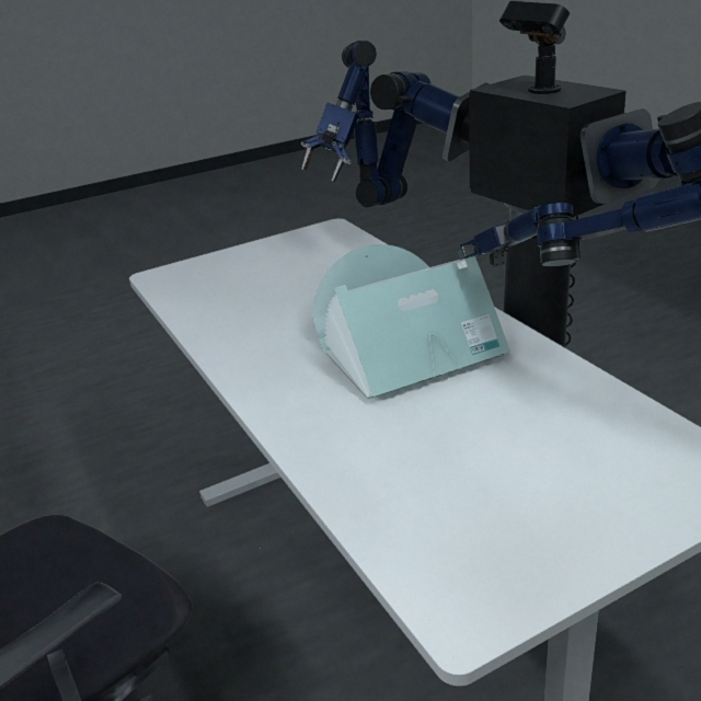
(1) Which is farther out, the spot at column 142, row 529 or the light teal accordion folder at column 414, row 326? Return JSON.
Solution: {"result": "spot at column 142, row 529"}
(2) Which is farther from the spot the photo was taken from, the spot at column 552, row 311 or the spot at column 283, row 445? Return JSON.
Solution: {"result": "spot at column 552, row 311"}
(3) Where along the depth axis is the spot at column 77, row 571, counting from the camera, in cm? Round it. Return JSON.
Solution: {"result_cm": 165}
(4) From where the camera is, is the spot at column 265, row 388 the more distant one compared to the spot at column 358, row 114? Return JSON.
Solution: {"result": false}
(5) How far from the camera would you say the spot at column 284, row 257 is, in cm? Round it. Return JSON.
Solution: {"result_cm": 234}
(6) Could you tell me how far apart the spot at column 552, row 311 and the spot at column 358, row 114 really are, in cm? Round it. Return JSON.
Solution: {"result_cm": 72}
